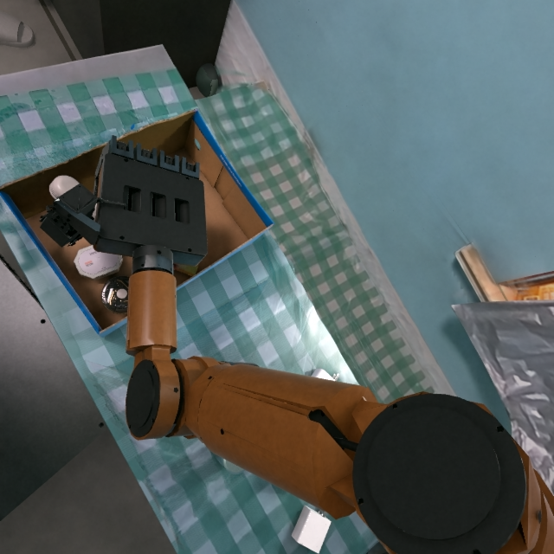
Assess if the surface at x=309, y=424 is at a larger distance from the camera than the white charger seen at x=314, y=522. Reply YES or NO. NO
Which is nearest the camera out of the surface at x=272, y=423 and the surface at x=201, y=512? the surface at x=272, y=423
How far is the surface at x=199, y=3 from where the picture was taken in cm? Depth: 114 cm.
